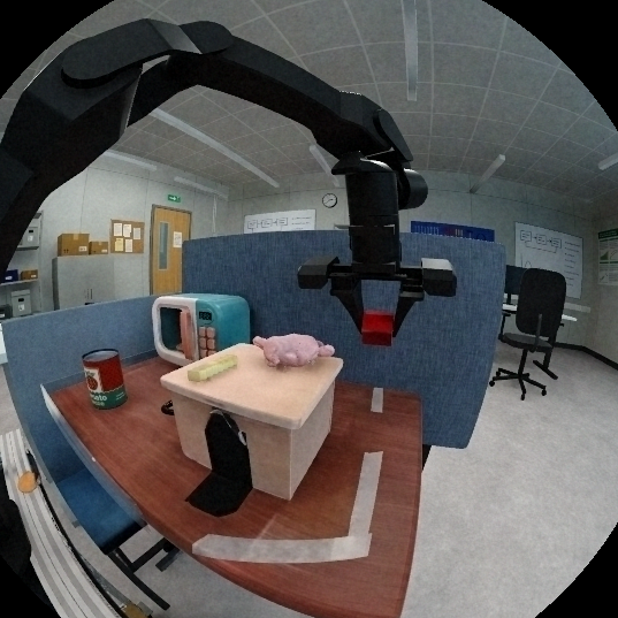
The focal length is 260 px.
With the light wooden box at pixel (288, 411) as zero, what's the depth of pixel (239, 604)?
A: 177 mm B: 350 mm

A

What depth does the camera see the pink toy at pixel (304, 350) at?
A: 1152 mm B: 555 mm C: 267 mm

C

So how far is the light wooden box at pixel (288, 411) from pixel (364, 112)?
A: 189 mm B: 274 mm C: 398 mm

B

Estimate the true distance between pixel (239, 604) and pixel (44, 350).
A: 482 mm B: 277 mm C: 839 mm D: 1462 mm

C

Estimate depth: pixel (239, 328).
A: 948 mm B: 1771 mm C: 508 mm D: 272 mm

C

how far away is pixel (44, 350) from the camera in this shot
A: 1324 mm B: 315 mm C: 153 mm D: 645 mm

B

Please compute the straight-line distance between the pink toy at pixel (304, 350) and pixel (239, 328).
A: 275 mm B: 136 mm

A

